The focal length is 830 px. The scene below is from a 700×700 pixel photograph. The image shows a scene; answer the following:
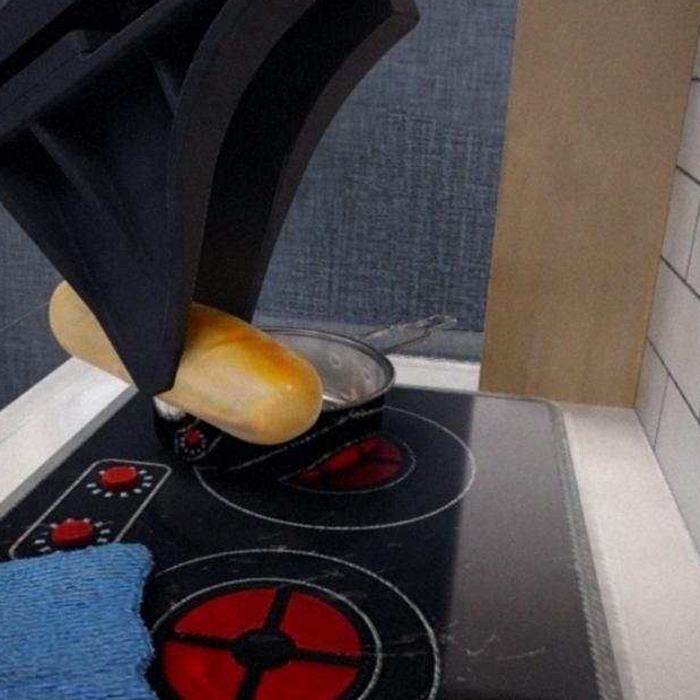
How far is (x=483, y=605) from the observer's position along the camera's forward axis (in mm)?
236

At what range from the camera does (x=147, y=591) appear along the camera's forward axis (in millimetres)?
235

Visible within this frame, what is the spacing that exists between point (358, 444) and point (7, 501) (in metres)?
0.123

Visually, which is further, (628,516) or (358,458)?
(358,458)

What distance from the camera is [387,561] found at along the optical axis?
255mm

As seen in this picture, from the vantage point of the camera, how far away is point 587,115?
0.351 m

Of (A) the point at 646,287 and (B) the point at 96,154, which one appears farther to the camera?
(A) the point at 646,287

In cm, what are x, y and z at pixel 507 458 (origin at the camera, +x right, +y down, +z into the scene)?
(6.2, 4.3, 32.5)

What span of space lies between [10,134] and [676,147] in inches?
10.52

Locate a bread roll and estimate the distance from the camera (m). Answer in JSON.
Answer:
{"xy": [274, 377], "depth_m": 0.221}

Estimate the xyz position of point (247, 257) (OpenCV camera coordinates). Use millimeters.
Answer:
(-30, -27, 246)

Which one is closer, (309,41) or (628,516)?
(309,41)

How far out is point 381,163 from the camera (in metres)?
0.492

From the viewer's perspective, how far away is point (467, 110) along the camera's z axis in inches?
18.70

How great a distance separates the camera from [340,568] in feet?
0.821

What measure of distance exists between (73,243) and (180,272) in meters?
0.038

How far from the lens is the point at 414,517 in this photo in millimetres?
280

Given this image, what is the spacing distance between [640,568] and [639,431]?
0.367ft
